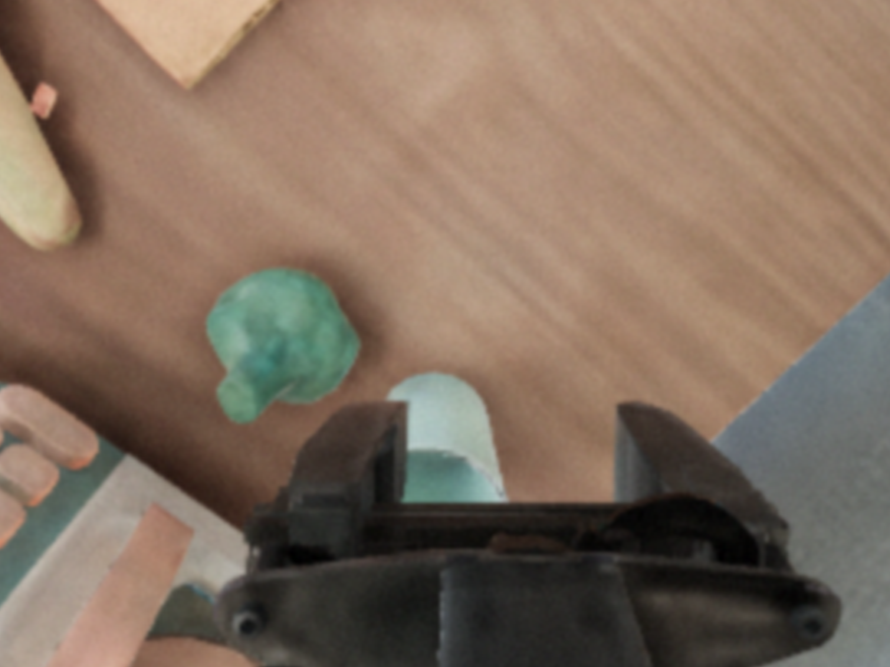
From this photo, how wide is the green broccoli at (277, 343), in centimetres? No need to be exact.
4

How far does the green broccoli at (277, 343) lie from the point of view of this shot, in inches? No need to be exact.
10

